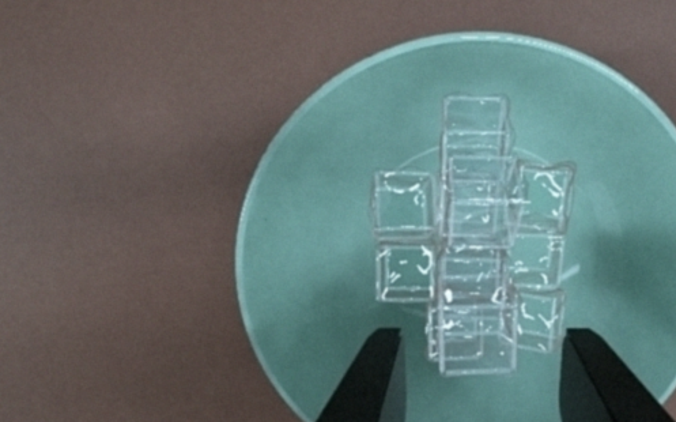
Operator: I wonder if the spot at column 11, row 345 is further away from the camera than the ice cube at column 471, row 184.
Robot: Yes.
Operator: Of the spot at column 26, row 183 and the clear ice cubes at column 491, row 323, which sits deeper in the scene? Tell me briefly.
Robot: I think the spot at column 26, row 183.
Operator: Tell me the distance from the viewpoint to the spot at column 214, row 142. [millimetres] Tell me briefly.
Robot: Roughly 190 mm.
Operator: What depth does the camera see the spot at column 189, row 421 at? [millimetres] Tell me briefly.
Robot: I'd say 223 mm.
Operator: Given the spot at column 151, row 309 and the spot at column 320, row 176, return the one farther from the camera. Tell me briefly.
Robot: Probably the spot at column 151, row 309.
